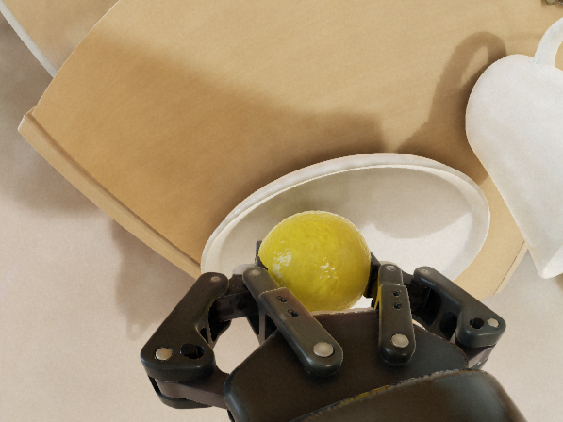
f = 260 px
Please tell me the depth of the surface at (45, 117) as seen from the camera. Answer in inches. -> 4.4 inches.
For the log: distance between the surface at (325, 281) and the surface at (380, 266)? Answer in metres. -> 0.033 metres.
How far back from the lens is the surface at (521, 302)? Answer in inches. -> 14.0 inches.
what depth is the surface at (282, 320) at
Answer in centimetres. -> 8.2 centimetres.
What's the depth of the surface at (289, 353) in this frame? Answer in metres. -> 0.075 metres.
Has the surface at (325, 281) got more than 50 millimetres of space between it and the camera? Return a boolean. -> True
